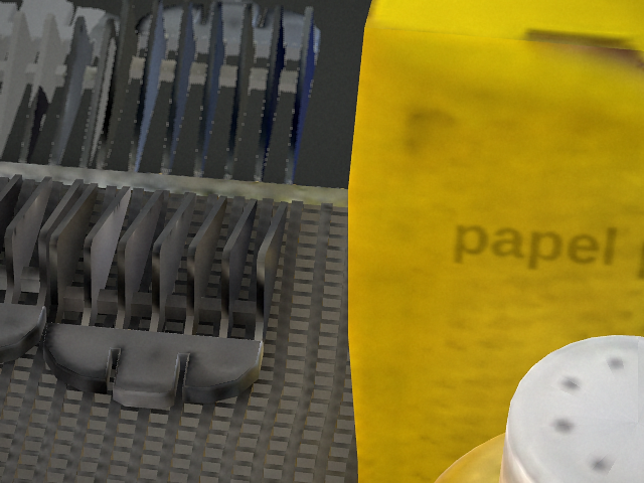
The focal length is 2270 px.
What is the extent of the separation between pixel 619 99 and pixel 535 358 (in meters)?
0.06

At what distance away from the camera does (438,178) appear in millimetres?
383

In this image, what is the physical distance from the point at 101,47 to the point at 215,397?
0.294ft

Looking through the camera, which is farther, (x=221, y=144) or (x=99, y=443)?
(x=221, y=144)

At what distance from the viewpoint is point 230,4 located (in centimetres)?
51.1

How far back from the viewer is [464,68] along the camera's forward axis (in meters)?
0.37

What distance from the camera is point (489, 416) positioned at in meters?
0.42

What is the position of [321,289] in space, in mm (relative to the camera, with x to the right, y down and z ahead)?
(0, 11, 521)

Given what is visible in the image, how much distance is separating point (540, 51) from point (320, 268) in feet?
0.56

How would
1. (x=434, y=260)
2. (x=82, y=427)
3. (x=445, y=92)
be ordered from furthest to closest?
(x=82, y=427) → (x=434, y=260) → (x=445, y=92)

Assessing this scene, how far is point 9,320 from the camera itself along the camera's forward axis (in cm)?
50.3

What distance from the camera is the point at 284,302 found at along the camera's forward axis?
51.7 centimetres

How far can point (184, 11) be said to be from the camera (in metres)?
0.51

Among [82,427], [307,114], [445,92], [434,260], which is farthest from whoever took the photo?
[307,114]

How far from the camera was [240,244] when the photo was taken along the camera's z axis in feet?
1.69

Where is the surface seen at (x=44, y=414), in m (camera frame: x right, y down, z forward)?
(-0.060, 0.037, 0.489)

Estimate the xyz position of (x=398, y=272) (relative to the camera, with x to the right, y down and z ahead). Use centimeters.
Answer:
(1.4, 0.5, 39.8)

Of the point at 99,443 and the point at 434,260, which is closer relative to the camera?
the point at 434,260

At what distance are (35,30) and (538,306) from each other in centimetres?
17.1

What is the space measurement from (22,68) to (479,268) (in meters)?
0.17

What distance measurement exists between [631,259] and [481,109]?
41 mm

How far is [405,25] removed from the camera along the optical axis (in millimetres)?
365

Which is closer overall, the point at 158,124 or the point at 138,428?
the point at 138,428
